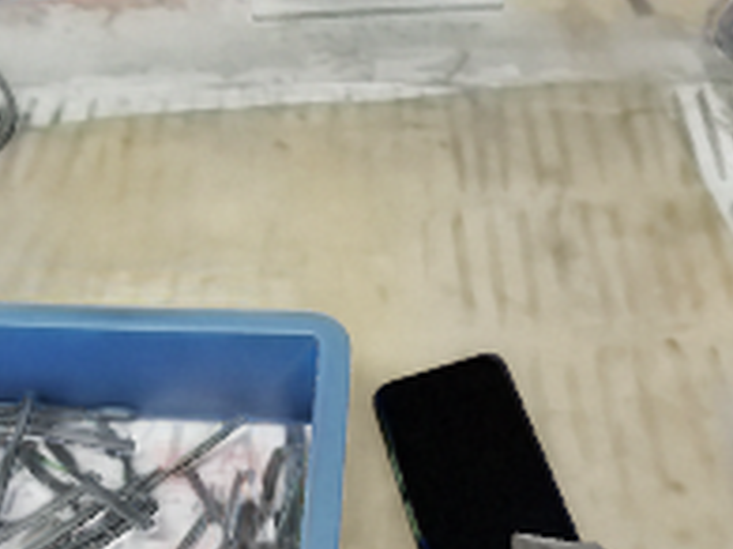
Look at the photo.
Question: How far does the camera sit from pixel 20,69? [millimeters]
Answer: 604 mm

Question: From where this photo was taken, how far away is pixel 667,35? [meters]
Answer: 0.64 m

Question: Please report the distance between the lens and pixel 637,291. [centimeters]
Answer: 49 cm

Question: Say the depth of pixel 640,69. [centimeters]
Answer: 62 cm

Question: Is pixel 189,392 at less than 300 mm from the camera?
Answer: No

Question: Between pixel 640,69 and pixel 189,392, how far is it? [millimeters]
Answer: 415 mm

